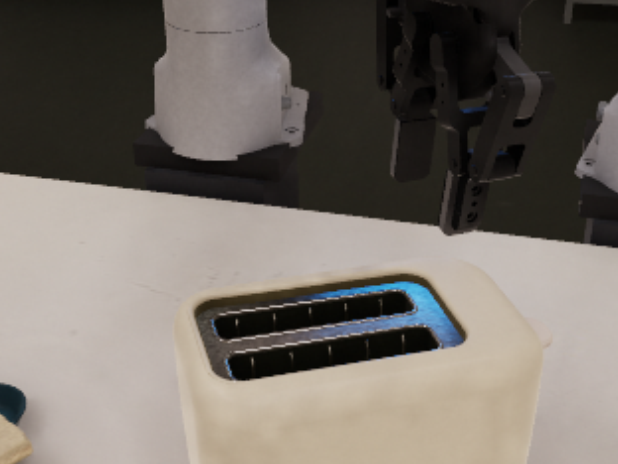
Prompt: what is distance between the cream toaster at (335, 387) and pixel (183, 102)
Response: ~605 mm

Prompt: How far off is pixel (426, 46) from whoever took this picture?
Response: ~490 mm

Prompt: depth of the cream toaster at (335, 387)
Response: ~558 mm

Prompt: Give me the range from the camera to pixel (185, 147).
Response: ~1111 mm

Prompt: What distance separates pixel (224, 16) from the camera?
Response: ~1042 mm

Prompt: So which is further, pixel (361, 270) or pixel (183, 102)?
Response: pixel (183, 102)

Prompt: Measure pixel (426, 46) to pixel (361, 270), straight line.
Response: ~209 mm

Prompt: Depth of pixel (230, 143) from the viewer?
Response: ~1101 mm

